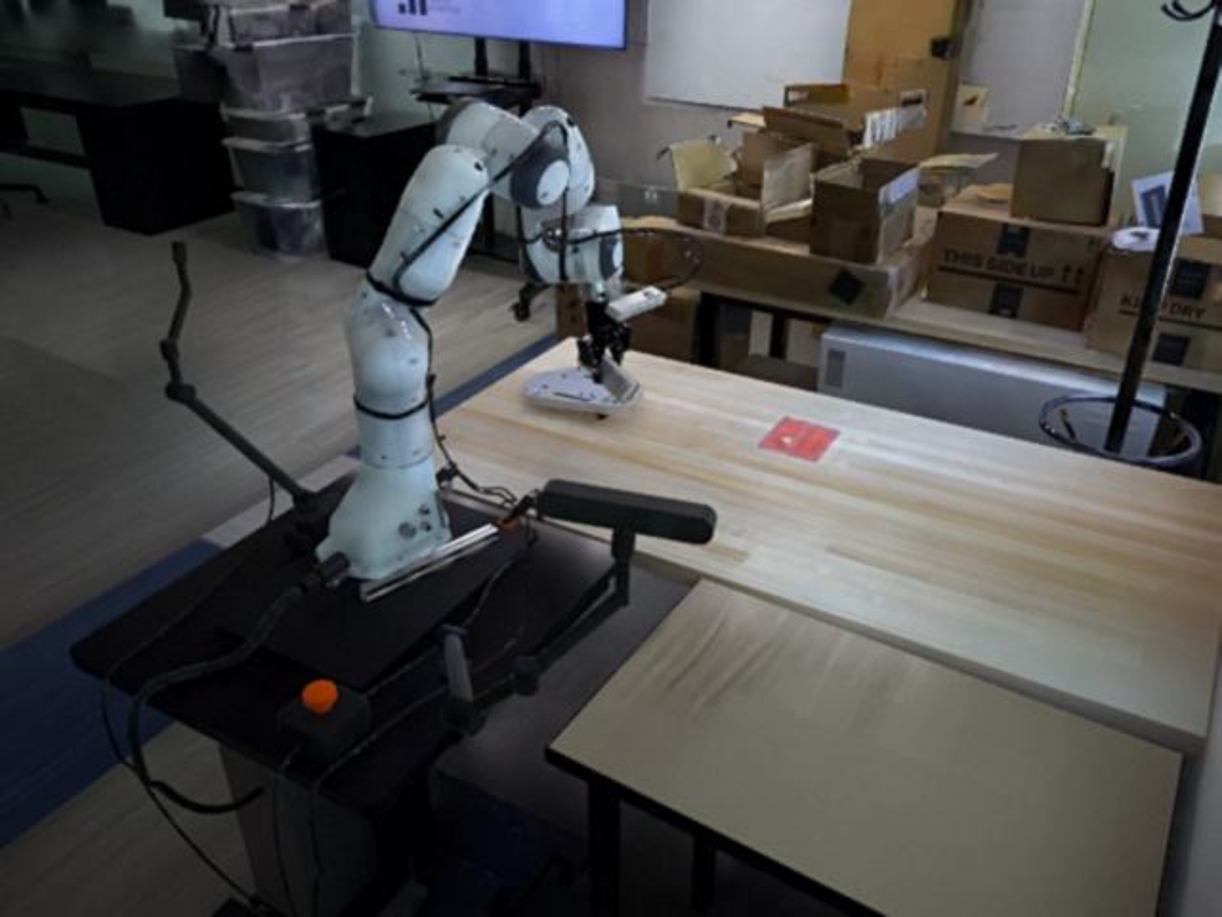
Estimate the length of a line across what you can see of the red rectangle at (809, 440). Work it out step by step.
Actual span: about 19.7 cm
Edges: (755, 427), (845, 450)
Apparent span = sqrt((845 - 755)^2 + (450 - 427)^2) = 93 px
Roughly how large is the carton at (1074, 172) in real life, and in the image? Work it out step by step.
Actual span: about 23.6 cm
Edges: (1017, 164), (1116, 179)
Apparent span = sqrt((1116 - 1017)^2 + (179 - 164)^2) = 100 px
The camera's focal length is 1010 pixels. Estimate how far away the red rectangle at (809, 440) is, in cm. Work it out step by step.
Distance = focal length * actual span / apparent span = 1010 * 19.7 / 93 = 213.9 cm
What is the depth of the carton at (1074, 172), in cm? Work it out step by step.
Distance = focal length * actual span / apparent span = 1010 * 23.6 / 100 = 238.4 cm
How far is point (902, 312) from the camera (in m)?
2.74
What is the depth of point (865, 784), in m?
1.30
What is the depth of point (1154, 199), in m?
2.55
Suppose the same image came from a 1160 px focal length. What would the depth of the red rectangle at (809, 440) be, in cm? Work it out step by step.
Distance = focal length * actual span / apparent span = 1160 * 19.7 / 93 = 245.7 cm
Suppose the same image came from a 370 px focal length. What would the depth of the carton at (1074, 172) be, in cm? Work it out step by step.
Distance = focal length * actual span / apparent span = 370 * 23.6 / 100 = 87.3 cm
